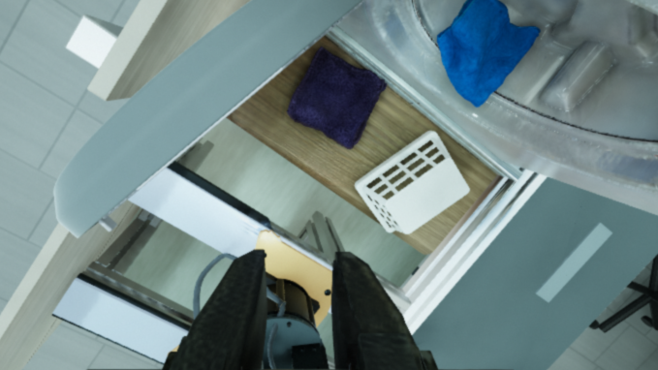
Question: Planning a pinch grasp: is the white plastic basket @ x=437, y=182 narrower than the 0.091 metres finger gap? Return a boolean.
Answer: false

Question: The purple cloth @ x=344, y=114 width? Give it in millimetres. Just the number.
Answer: 108

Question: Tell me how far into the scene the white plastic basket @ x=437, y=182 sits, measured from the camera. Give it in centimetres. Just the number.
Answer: 42.5

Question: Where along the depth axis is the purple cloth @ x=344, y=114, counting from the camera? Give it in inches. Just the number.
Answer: 17.4

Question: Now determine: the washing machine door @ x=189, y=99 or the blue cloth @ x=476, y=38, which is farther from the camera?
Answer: blue cloth

